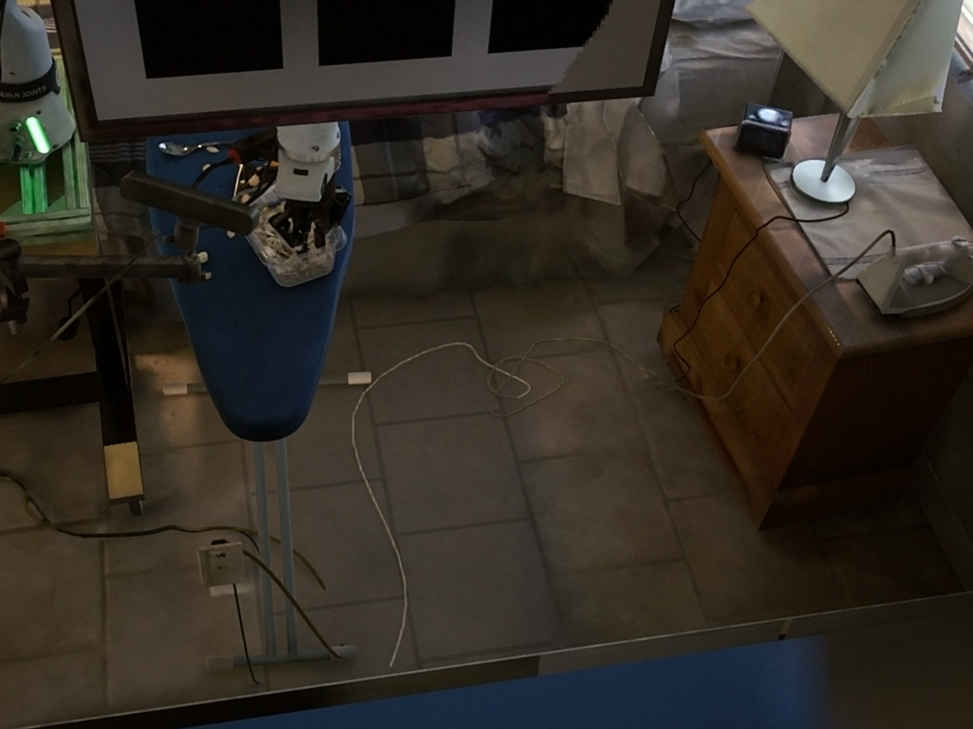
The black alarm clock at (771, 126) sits 2.56 m from the camera.
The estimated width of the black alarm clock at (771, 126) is 0.11 m.
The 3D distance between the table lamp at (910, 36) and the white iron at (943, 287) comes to 0.47 m.
